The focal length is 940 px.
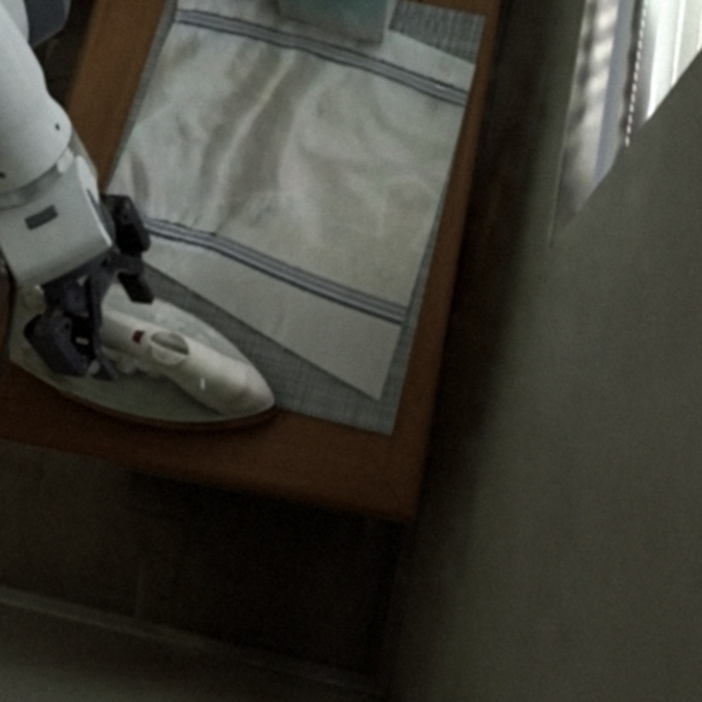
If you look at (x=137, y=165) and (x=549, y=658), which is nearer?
(x=549, y=658)

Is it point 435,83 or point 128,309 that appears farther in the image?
point 435,83

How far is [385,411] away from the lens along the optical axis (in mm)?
872

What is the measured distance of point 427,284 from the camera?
0.901 metres

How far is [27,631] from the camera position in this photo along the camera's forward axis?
1.108m

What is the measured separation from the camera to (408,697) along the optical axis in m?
1.089

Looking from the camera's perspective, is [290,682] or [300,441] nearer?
[300,441]

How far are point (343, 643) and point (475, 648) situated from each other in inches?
28.64

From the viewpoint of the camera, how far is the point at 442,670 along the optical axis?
0.884 metres

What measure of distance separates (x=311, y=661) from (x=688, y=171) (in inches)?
44.95

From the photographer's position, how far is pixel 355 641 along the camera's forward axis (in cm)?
143.6

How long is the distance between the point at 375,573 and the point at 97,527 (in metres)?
0.436

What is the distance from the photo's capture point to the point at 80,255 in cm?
57.6

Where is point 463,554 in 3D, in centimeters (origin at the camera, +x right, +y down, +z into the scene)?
(10.3, 18.7, 89.4)

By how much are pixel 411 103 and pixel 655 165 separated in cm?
46.8

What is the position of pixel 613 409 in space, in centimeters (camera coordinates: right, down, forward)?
(13.4, 3.0, 49.6)

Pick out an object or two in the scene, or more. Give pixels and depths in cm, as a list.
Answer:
- woven mat (327, 392): 87.4 cm
- towel (274, 151): 92.2 cm

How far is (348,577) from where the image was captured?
1.455 metres
